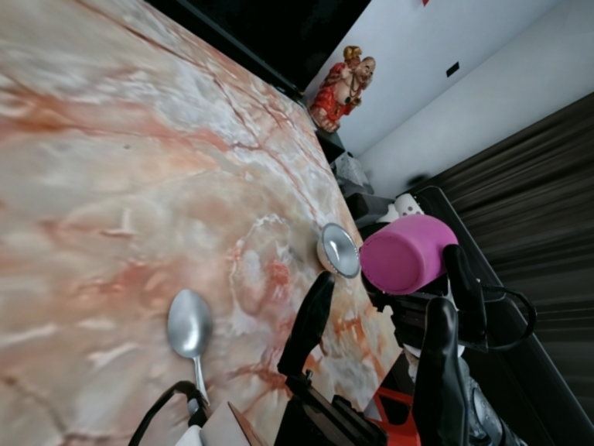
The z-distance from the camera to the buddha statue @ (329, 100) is 1.219 metres.
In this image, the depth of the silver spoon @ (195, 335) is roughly 0.192 metres.
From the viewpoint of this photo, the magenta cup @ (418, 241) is 0.146 metres away.
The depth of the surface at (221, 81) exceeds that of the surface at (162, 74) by 0.114 metres.
